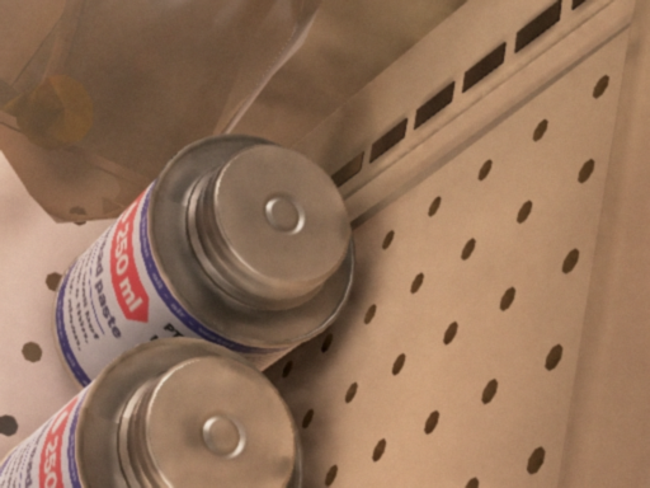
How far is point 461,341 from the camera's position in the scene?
42.5 centimetres

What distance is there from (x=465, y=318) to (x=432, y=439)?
0.03 m

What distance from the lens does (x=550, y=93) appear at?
1.453 ft

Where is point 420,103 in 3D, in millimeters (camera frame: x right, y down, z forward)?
(29, -42, 509)

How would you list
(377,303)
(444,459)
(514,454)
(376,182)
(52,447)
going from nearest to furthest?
(514,454)
(444,459)
(52,447)
(377,303)
(376,182)

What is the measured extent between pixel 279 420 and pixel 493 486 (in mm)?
84

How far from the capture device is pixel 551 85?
17.49 inches

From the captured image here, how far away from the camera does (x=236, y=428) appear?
43.9 cm

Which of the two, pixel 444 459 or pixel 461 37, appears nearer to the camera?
pixel 444 459

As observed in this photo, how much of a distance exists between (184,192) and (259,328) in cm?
4.4

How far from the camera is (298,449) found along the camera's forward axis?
46.5 cm

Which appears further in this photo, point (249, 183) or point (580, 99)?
point (249, 183)

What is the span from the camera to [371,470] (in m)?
0.44

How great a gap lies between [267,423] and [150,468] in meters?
0.04

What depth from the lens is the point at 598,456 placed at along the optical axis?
0.34 m

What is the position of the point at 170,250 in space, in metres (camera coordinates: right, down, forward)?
(-0.043, 0.002, 0.472)

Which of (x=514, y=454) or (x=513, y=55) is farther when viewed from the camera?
(x=513, y=55)

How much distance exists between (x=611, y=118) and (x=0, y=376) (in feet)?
0.70

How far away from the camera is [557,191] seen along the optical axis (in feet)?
1.36

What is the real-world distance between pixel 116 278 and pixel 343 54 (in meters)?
0.14

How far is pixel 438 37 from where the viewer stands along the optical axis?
0.52 metres

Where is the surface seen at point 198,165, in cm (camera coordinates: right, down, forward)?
(-3.6, -2.2, 48.8)

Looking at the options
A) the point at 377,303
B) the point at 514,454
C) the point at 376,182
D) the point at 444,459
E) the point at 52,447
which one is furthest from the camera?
the point at 376,182
